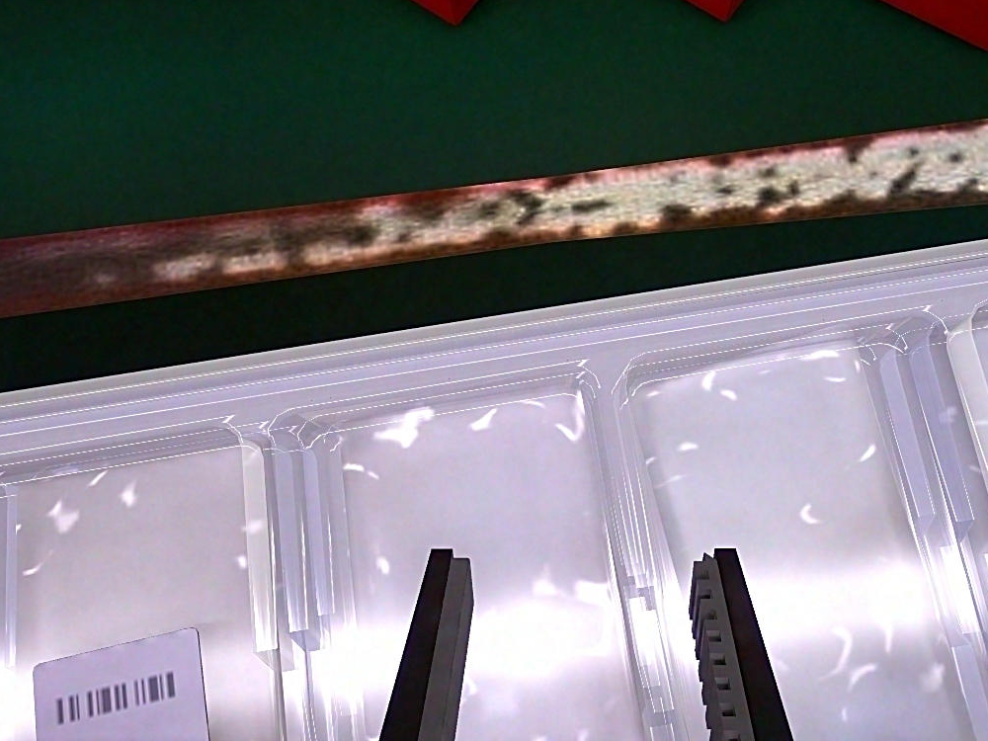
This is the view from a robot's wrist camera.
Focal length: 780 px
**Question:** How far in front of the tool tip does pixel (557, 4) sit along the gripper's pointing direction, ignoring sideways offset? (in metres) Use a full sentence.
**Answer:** In the gripper's forward direction, the gap from the tips to pixel (557, 4) measures 0.196 metres.

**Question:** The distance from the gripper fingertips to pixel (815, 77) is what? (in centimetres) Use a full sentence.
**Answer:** The Euclidean distance from the gripper fingertips to pixel (815, 77) is 19.8 centimetres.

